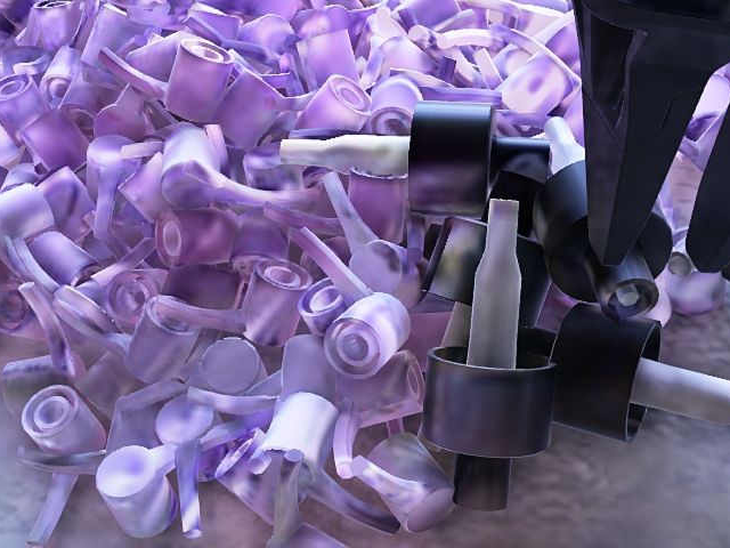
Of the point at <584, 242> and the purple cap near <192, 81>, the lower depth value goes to the point at <584, 242>.
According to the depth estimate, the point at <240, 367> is 10.8in from the camera.
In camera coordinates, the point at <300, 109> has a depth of 11.8in.
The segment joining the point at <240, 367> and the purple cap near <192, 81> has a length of 3.2in.
